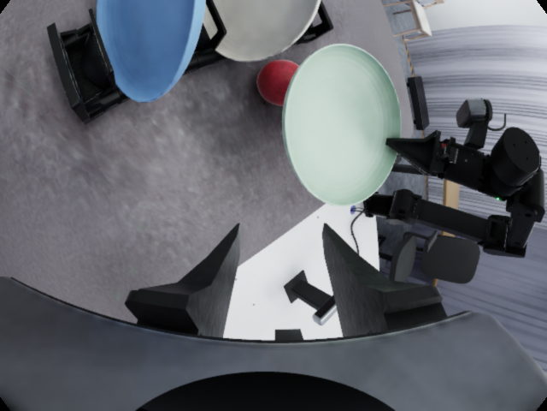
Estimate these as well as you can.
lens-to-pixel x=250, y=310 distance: 0.427 m
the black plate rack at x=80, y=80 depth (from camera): 0.186 m
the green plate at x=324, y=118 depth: 0.256 m
